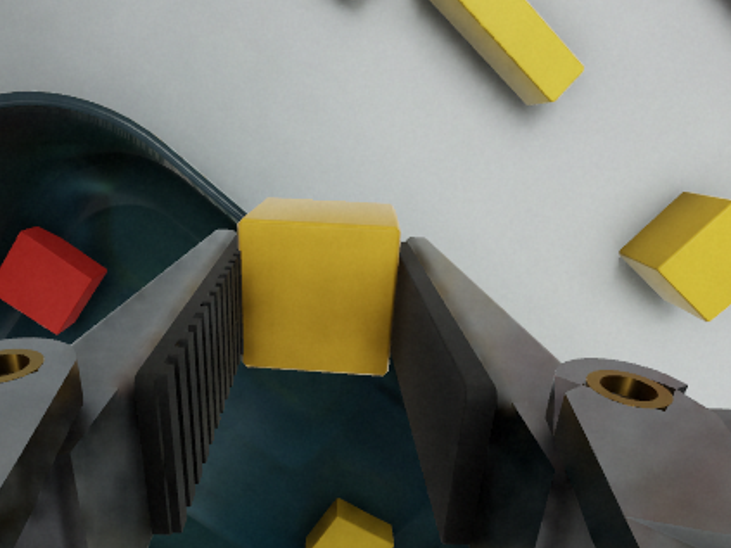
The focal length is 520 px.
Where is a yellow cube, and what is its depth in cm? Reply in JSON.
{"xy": [334, 275], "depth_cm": 9.5}
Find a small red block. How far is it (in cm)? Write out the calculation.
Position in the image: (52, 294)
Edges: (24, 312), (68, 243)
Size in pixels = sqrt((68 - 24)**2 + (312 - 243)**2) = 82 px
Physical size ~ 3.0 cm
Depth = focal length * physical size / size in pixels = 520 * 3.0 / 82 = 19.0 cm
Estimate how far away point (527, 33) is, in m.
0.149
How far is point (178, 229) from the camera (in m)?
0.191
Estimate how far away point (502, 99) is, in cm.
17.6
